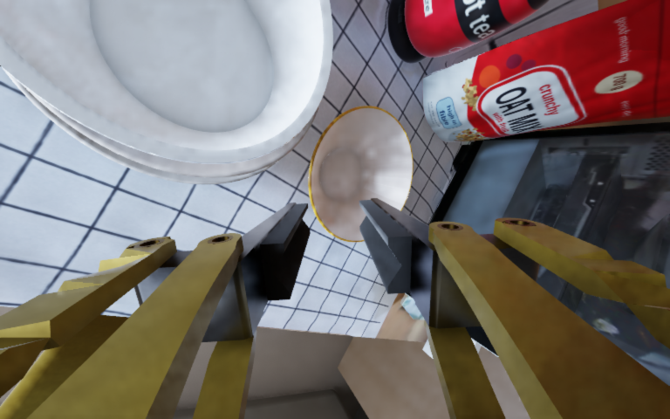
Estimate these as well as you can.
(1) Tell me the depth offset from the surface at (98, 136) to the white bowl at (379, 170). Tell me briefly.
Solution: 17.9 centimetres.
(2) Is the red cereal bag at (616, 44) less than 9 centimetres from the camera?
Solution: no
(3) Give the 3D distance separating the red cereal bag at (616, 44) and the white bowl at (379, 170). Answer in a sentence.
Solution: That's roughly 23.8 centimetres.
(4) Estimate how far the surface at (505, 329) lies from the surface at (98, 136) in the physical scene. Answer in a sentence.
Solution: The distance is about 18.0 centimetres.
